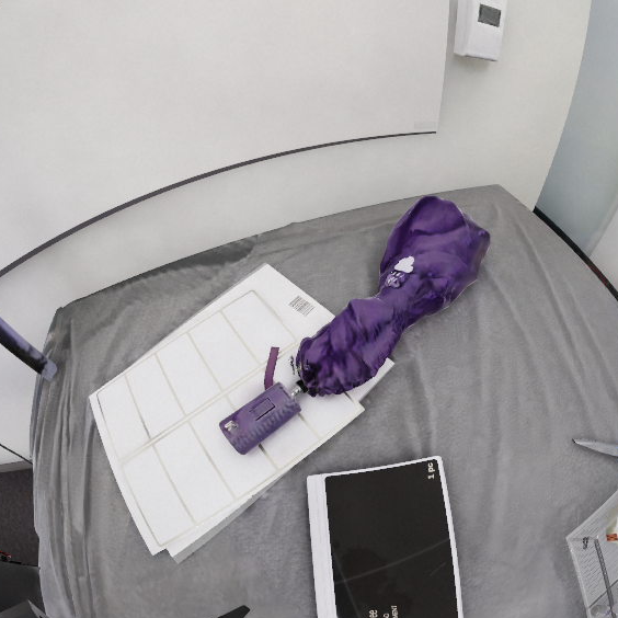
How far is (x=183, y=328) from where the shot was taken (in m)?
0.376

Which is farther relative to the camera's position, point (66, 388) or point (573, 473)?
point (66, 388)

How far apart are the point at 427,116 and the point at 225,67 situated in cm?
30.3

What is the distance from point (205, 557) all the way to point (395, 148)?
0.578 m

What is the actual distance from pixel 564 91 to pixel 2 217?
1026 mm

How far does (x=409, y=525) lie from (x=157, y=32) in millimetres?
536

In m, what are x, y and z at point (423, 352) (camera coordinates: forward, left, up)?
(0.330, -0.129, -0.048)

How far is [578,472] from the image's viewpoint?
0.705 feet

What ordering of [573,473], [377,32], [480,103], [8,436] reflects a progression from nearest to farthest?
[573,473] → [377,32] → [480,103] → [8,436]

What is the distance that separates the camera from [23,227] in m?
0.302

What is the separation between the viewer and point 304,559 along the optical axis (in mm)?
214

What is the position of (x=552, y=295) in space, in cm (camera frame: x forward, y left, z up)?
(36.0, -36.1, 2.3)

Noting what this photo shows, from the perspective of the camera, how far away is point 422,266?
0.329 meters

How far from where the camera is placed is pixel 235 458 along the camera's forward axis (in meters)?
0.273

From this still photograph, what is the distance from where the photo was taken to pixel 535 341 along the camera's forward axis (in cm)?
32.1

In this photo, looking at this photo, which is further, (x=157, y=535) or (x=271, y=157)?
(x=271, y=157)

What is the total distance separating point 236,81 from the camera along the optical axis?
0.949ft
